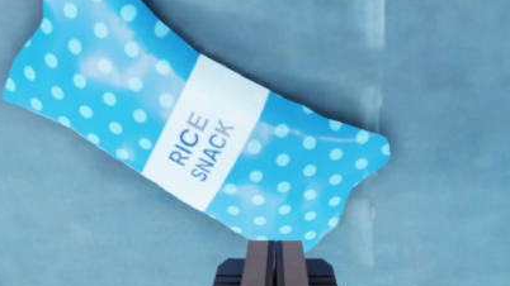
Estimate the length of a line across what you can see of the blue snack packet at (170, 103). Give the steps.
Real size: about 12.2 cm
Endpoints: (42, 21), (341, 212)
Apparent size = sqrt((341 - 42)^2 + (212 - 21)^2) = 355 px
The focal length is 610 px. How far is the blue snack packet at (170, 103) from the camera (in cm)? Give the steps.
Depth = focal length * real size / apparent size = 610 * 12.2 / 355 = 21.0 cm
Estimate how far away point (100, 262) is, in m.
0.261
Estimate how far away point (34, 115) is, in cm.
22.4
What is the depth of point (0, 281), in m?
0.268
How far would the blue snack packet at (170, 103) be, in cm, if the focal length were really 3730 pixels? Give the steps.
Depth = focal length * real size / apparent size = 3730 * 12.2 / 355 = 128.2 cm
